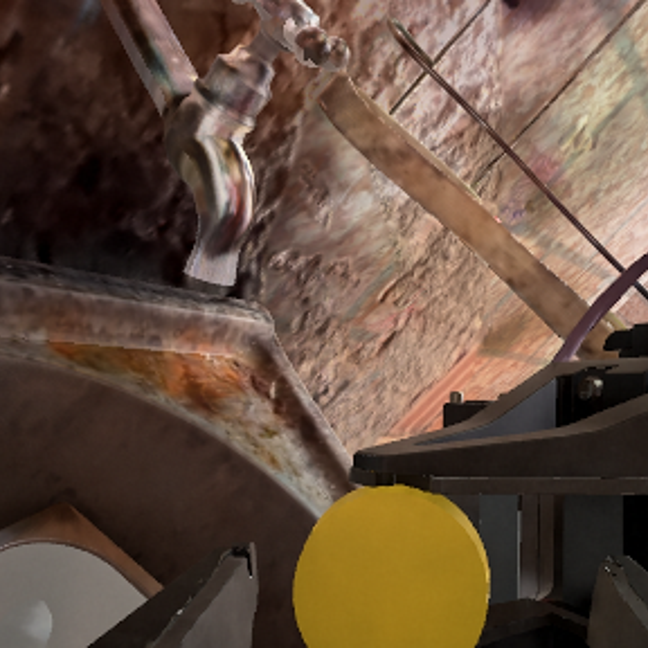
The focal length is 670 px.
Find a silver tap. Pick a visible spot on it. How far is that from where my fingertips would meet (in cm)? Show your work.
Where the fingertips would meet: pixel (421, 586), depth ≈ 9.5 cm
Silver tap: pixel (280, 14), depth ≈ 21.8 cm
Forward = object depth - fingertip depth = 21.8 - 9.5 = 12.3 cm
Right of the fingertips ≈ -4.4 cm
Down from the fingertips ≈ -13.8 cm
Distance = √(forward² + right² + down²) = √(12.3² + (-4.4)² + (-13.8)²) = 19.0 cm
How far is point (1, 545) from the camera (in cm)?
38.2
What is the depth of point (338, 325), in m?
0.702
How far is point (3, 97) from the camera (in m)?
0.340
